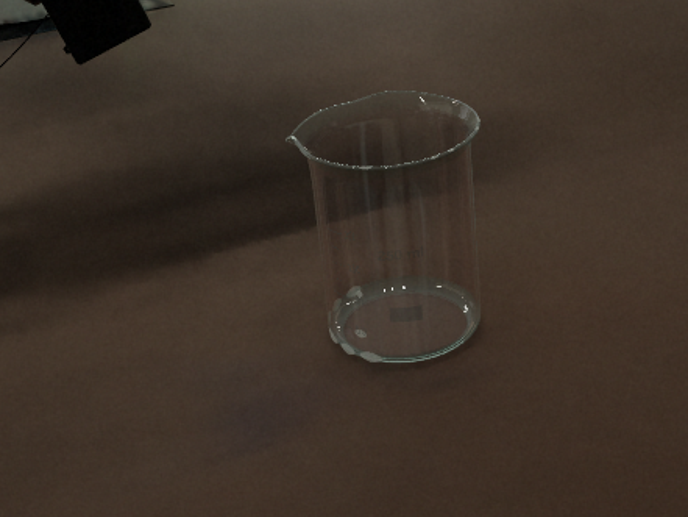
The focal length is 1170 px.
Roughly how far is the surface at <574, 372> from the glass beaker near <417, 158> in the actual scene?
11.7 centimetres

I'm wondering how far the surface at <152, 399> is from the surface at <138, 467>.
4.6 centimetres

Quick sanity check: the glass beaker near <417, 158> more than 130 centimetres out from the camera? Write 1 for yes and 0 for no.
0

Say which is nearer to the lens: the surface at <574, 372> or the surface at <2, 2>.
the surface at <574, 372>

